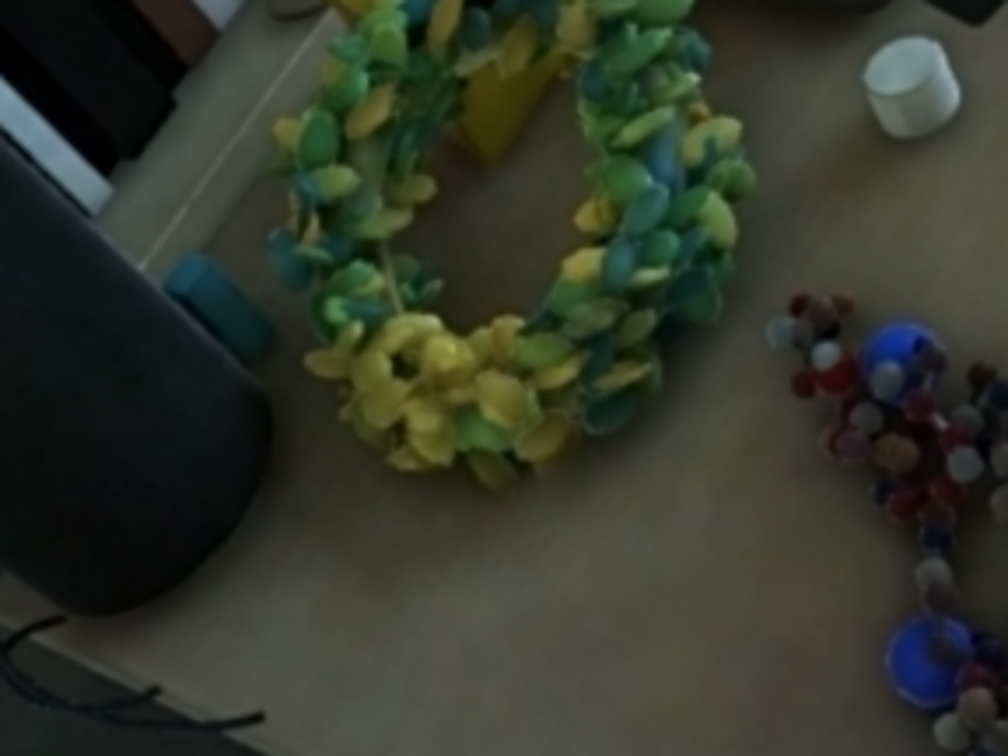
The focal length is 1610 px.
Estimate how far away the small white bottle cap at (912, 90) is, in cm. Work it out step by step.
Real size: about 3.0 cm
Edges: (892, 44), (930, 130)
Size in the image = sqrt((930 - 892)^2 + (130 - 44)^2) = 94 px
Distance from the camera = focal length * real size / size in the image = 1610 * 3.0 / 94 = 51.4 cm
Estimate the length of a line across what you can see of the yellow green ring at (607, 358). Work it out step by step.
Real size: about 16.0 cm
Edges: (280, 282), (734, 122)
Size in the image = sqrt((734 - 280)^2 + (282 - 122)^2) = 481 px
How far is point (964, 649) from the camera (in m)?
0.390
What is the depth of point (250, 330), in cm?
59.9
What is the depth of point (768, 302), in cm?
50.1
